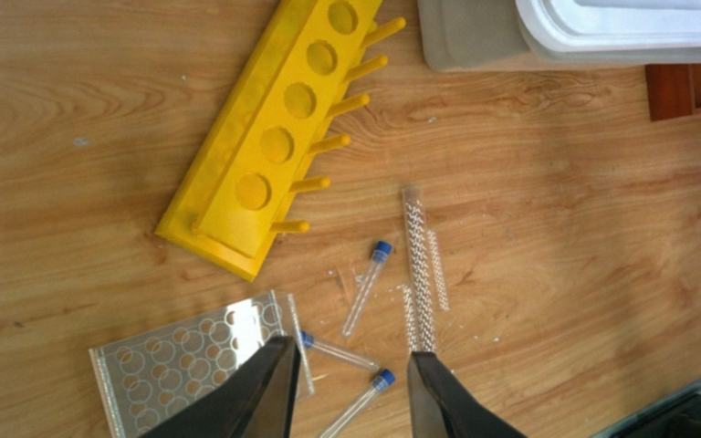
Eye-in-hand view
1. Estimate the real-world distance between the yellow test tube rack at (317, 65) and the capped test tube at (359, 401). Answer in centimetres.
My estimate is 26.8 centimetres.
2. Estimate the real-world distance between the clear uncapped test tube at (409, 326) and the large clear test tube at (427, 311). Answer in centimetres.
My estimate is 2.0 centimetres.
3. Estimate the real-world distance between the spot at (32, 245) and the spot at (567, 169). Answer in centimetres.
My estimate is 50.4 centimetres.
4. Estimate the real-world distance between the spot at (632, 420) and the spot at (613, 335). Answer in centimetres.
My estimate is 10.6 centimetres.
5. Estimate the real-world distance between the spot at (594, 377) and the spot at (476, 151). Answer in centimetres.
My estimate is 29.1 centimetres.
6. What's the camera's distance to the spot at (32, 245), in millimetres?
Roughly 357 millimetres.
